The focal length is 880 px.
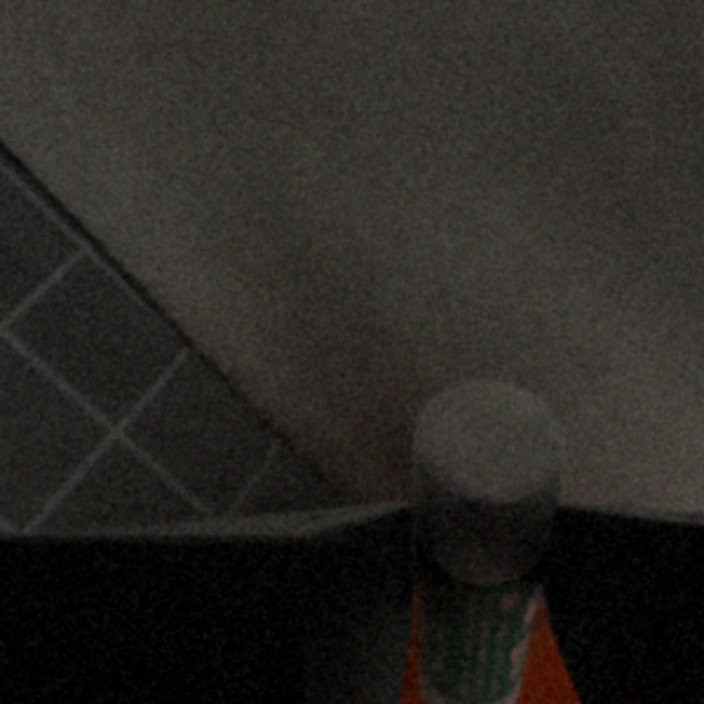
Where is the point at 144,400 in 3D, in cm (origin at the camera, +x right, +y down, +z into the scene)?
(-6.7, 1.5, 29.8)

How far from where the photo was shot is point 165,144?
0.774ft

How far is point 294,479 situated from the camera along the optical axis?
1.074 ft

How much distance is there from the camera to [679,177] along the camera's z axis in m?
0.151

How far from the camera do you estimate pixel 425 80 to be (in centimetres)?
16.8

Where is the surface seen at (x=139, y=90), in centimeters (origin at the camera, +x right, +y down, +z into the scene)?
(-5.4, -6.7, 22.4)

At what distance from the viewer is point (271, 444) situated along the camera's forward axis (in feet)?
1.063

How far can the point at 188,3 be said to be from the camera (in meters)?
0.190

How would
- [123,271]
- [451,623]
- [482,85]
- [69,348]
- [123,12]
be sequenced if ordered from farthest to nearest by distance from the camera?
[123,271] → [69,348] → [123,12] → [482,85] → [451,623]

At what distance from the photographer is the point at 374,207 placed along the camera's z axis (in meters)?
0.206

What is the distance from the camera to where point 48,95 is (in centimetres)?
25.1

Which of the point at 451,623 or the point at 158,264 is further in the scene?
the point at 158,264

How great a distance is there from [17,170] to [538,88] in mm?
193

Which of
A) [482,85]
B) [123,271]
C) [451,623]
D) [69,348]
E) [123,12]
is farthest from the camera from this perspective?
[123,271]

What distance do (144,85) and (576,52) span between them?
0.396ft

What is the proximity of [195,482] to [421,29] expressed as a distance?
0.624 ft

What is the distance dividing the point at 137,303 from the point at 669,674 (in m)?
0.245

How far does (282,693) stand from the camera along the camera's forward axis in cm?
6.7

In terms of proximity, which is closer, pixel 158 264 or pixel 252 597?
pixel 252 597

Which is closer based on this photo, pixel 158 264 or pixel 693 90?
pixel 693 90

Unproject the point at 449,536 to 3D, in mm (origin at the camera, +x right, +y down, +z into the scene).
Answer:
(12, 23, 113)
